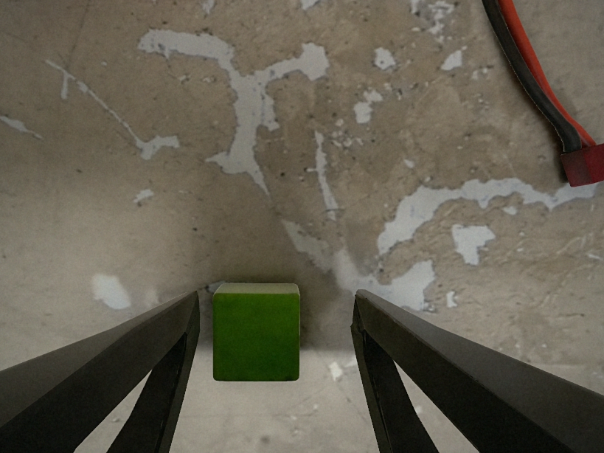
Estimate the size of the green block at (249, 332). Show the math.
Physical size ~ 2.9 cm
Opposite edges: (213, 332), (300, 332)
Size in pixels = 300 - 213 = 87 px
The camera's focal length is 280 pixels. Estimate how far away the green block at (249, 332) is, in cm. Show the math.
Depth = focal length * physical size / size in pixels = 280 * 2.9 / 87 = 9.3 cm
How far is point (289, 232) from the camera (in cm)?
10.7
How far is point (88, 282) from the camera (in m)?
0.108
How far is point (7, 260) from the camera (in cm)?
10.8
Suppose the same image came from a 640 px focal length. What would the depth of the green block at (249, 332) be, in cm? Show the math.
Depth = focal length * physical size / size in pixels = 640 * 2.9 / 87 = 21.3 cm
